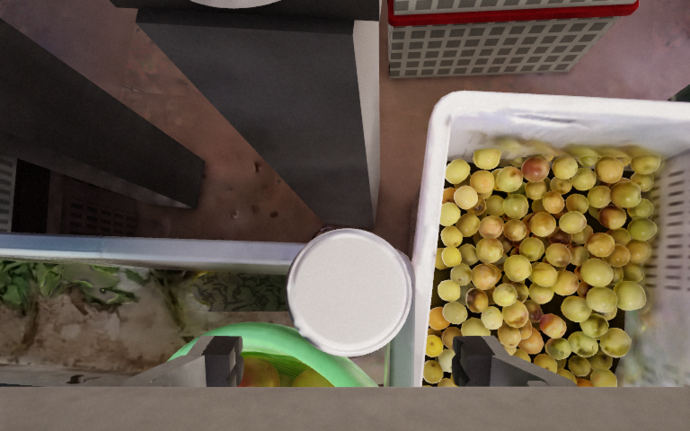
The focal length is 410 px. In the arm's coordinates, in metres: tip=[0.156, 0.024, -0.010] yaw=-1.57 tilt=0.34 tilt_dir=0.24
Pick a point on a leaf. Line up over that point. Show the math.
Leaf: pixel (95, 276)
Going straight down, the gripper lands at: (354, 338)
Error right in the image ~ -0.273 m
Error up in the image ~ 0.034 m
Image right, in the arm's axes = (cos(yaw), sin(yaw)) = (cos(-1.57), sin(-1.57)) = (0.001, -1.000)
Image up, in the arm's axes = (-sin(yaw), cos(yaw)) = (1.000, 0.001)
Move = error right * image right + error up * image up = -0.273 * (0.001, -1.000) + 0.034 * (1.000, 0.001) = (0.034, 0.273) m
Goal = tip + move = (0.156, 0.024) + (0.034, 0.273) = (0.190, 0.297) m
Length of the move = sqrt(0.034**2 + 0.273**2) = 0.275 m
Lined up before moving (within 0.02 m)? 0.275 >= 0.02, so no
